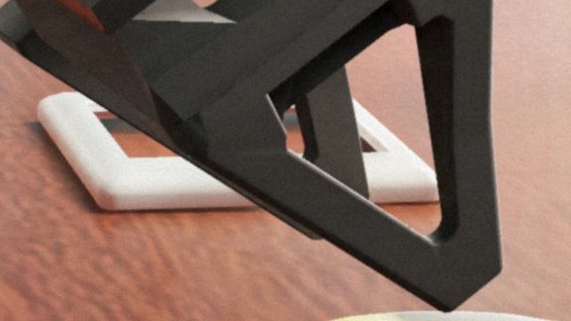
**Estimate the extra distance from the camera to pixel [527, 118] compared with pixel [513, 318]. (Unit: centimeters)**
22.8 centimeters.

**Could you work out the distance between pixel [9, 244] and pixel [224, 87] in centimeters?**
19.3 centimeters.

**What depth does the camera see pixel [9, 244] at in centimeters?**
66.6 centimeters.

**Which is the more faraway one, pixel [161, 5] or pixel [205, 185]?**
Pixel [205, 185].

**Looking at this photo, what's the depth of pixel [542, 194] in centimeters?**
72.7 centimeters.

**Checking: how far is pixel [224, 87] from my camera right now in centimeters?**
48.3 centimeters.

